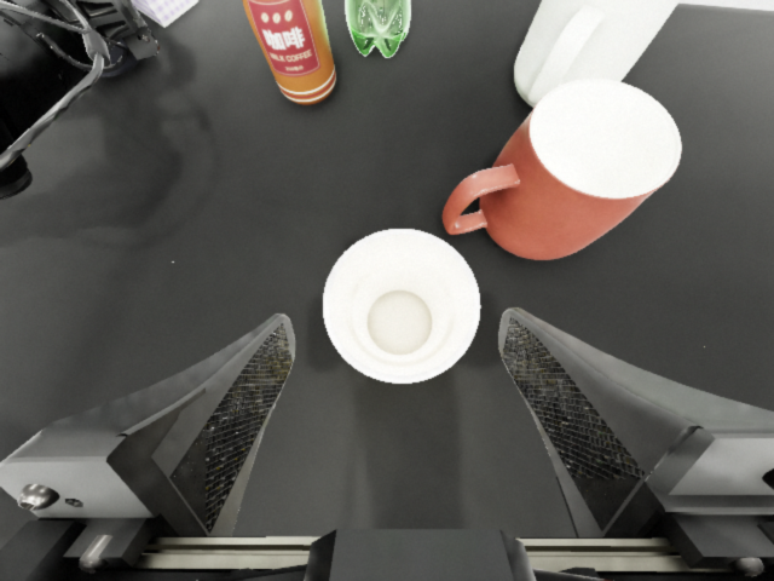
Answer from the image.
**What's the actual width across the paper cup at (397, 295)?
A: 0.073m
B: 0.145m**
A

